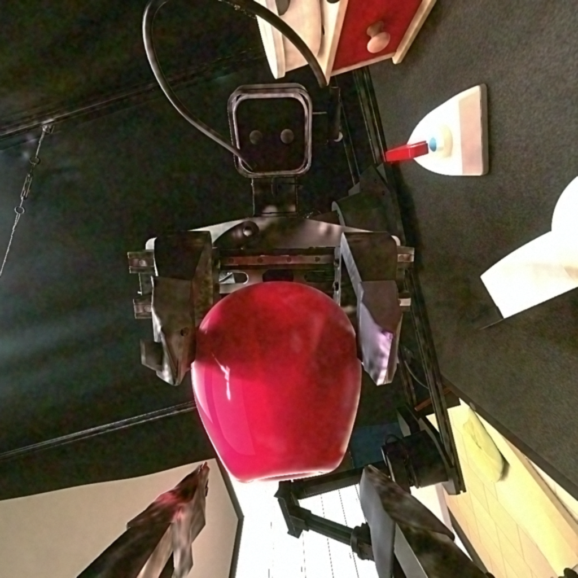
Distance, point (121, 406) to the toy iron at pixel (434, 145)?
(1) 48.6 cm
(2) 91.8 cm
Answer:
(2) 91.8 cm
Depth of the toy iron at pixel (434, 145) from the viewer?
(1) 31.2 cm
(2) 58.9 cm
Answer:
(1) 31.2 cm
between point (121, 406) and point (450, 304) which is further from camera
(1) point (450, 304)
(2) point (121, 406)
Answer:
(2) point (121, 406)
